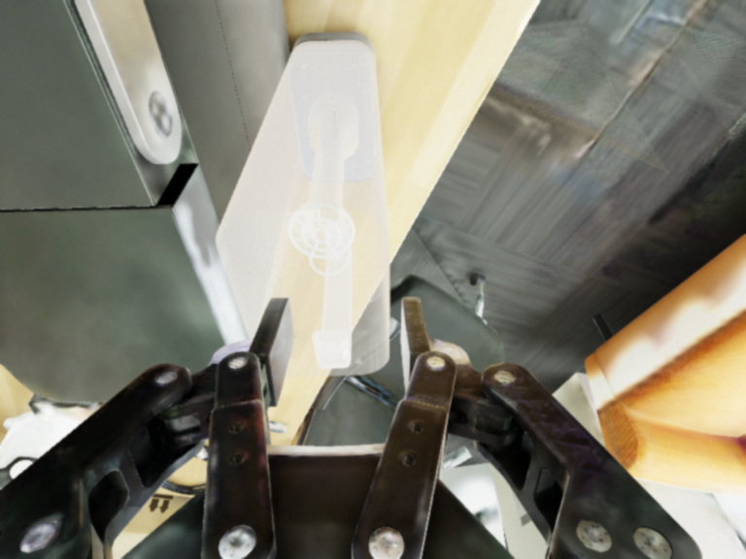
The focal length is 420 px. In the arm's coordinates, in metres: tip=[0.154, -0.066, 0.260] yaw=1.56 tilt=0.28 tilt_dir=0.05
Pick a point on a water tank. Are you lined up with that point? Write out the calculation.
Water tank: pixel (295, 174)
Where the gripper would land: (355, 87)
Gap right in the picture ≈ -0.024 m
Gap up in the picture ≈ 0.029 m, ignoring height (the point only appears below the landing spot because of the viewpoint)
Picture right, in the arm's axes = (cos(yaw), sin(yaw)) = (cos(1.56), sin(1.56)) = (0.011, 1.000)
Picture up, in the arm's axes = (-sin(yaw), cos(yaw)) = (-1.000, 0.011)
Move = gap right · picture right + gap up · picture up = -0.024 · (0.011, 1.000) + 0.029 · (-1.000, 0.011) = (-0.029, -0.024) m
Goal = tip + move = (0.154, -0.066) + (-0.029, -0.024) = (0.125, -0.090) m
Distance to move = √((-0.029)² + (-0.024)²) = 0.038 m
Lined up (within 0.02 m)? 0.038 ≥ 0.02, so no
